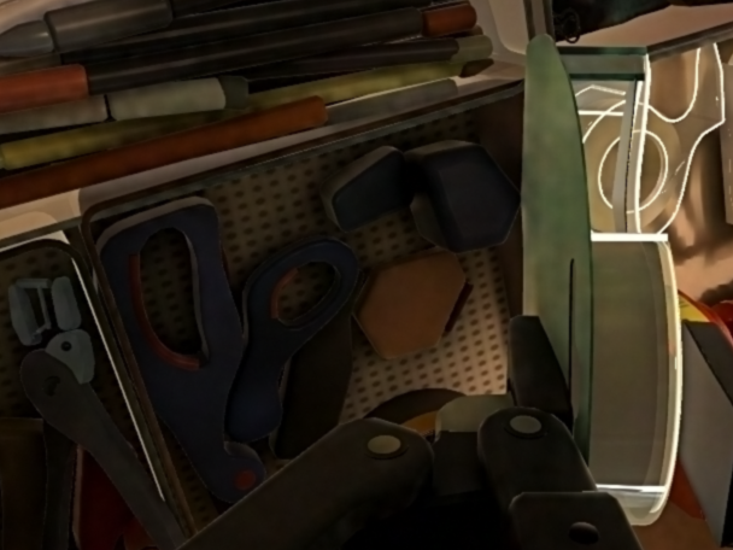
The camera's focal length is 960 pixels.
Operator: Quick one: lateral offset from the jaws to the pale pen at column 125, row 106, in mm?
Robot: 120 mm to the left
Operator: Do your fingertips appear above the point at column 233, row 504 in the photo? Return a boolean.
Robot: true
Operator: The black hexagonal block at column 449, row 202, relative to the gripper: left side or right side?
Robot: left
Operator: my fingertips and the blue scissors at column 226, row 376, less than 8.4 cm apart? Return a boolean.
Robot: false
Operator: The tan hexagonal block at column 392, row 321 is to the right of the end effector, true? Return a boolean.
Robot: false
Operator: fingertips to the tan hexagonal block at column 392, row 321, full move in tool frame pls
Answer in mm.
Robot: 47 mm to the left / 71 mm down / 187 mm forward
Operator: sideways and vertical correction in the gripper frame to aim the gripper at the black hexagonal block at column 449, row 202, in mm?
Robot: 26 mm to the left / 19 mm down
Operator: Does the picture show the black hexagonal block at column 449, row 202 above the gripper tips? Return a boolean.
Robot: true
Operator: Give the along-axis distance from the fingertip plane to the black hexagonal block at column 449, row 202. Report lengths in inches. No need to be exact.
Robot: 7 in
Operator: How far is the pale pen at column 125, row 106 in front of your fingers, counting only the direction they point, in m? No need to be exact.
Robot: 0.12 m
